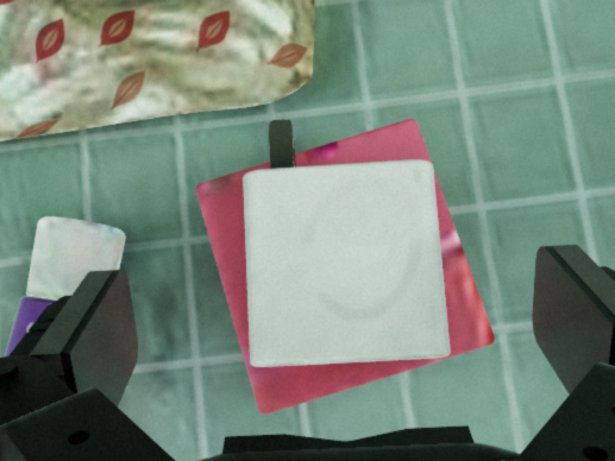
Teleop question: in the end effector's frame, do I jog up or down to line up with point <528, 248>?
Go down.
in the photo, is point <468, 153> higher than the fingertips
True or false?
True.
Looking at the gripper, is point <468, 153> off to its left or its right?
It's right for point <468, 153>.
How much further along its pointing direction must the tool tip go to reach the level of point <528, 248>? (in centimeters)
Around 11.5 cm forward.
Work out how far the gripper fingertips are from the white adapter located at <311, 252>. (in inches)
Close to 1.0 in.
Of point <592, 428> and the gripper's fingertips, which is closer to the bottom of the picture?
Point <592, 428> is closer to the bottom edge than the gripper's fingertips.
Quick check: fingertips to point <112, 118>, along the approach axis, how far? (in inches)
About 5.2 in.
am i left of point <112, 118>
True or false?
false
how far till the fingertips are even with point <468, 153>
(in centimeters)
I'd say 13.6 cm.
